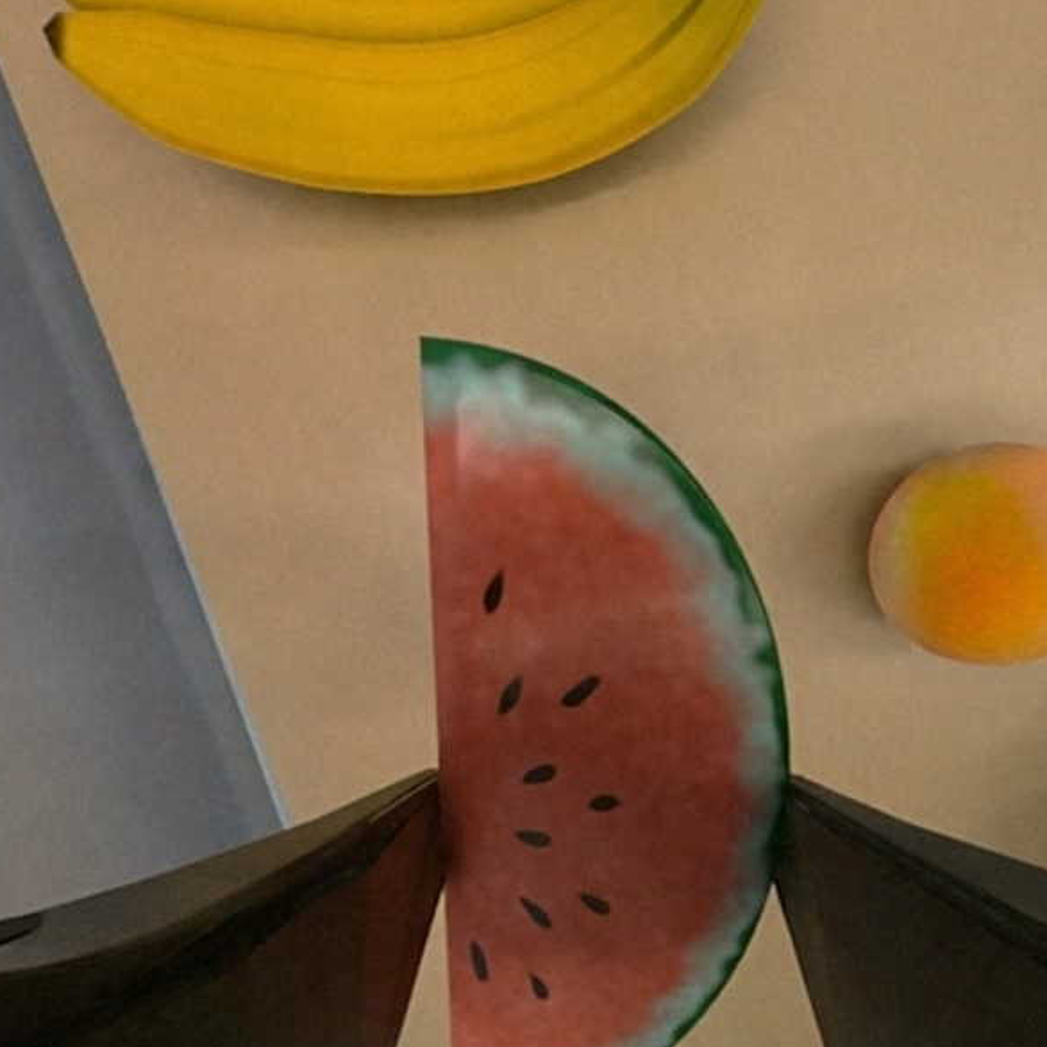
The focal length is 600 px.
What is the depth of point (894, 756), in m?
0.264
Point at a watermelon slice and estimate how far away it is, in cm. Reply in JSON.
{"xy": [594, 767], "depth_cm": 10.1}
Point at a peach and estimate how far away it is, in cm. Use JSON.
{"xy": [962, 560], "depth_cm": 18.0}
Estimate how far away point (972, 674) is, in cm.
25.6
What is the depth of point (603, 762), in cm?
10.0
